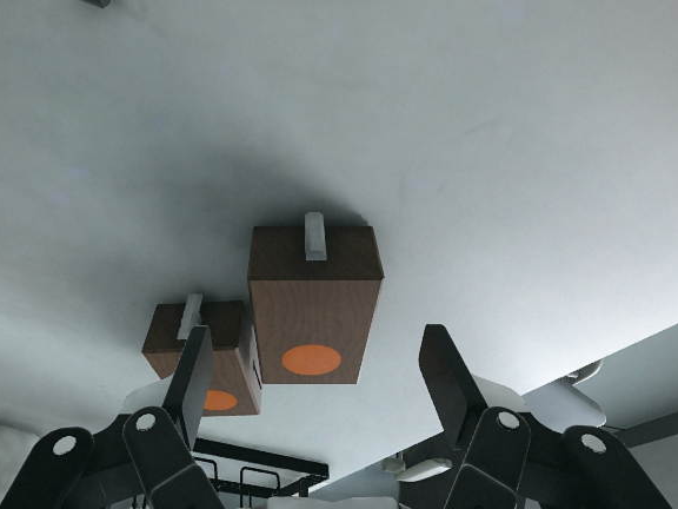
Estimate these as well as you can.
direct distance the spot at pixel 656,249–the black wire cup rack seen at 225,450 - 14.4 inches
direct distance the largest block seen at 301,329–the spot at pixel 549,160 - 4.9 inches
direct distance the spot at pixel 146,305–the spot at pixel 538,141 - 8.2 inches
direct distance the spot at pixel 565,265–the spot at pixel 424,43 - 5.7 inches
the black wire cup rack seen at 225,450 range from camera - 13.8 inches
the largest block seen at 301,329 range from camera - 6.7 inches
